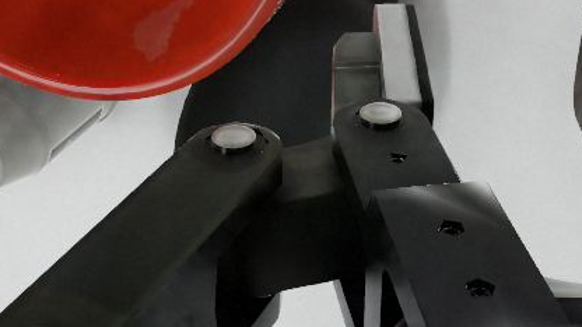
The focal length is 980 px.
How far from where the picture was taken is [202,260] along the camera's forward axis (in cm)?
10.5

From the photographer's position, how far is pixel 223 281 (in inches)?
4.87

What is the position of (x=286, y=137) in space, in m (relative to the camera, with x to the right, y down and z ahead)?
(-0.002, -0.010, 0.374)

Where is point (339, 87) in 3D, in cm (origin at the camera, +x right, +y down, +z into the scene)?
(0.7, -1.1, 14.2)

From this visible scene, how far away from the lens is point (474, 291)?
3.49 inches

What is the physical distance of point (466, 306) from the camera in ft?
0.282

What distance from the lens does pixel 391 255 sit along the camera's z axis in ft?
0.314

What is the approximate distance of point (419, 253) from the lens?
0.093 metres

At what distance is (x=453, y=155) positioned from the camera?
36.8 cm

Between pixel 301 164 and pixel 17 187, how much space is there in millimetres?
355

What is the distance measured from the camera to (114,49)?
325mm

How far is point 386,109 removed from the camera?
0.122m

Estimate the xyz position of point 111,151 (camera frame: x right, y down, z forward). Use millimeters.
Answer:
(-77, -5, 425)
